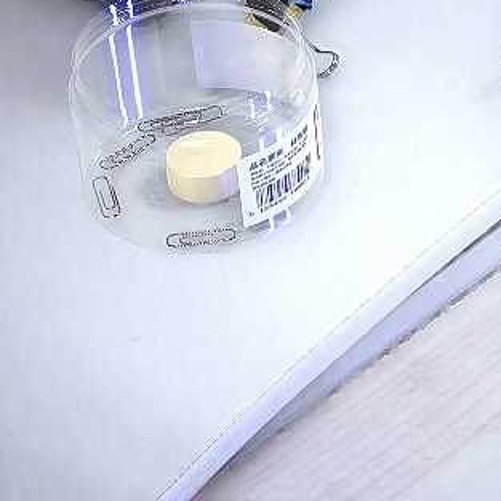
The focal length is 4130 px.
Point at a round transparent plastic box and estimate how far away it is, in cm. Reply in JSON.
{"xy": [196, 170], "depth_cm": 165.0}
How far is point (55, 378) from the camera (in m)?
1.623
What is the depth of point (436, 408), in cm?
168.4
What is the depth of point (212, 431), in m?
1.592
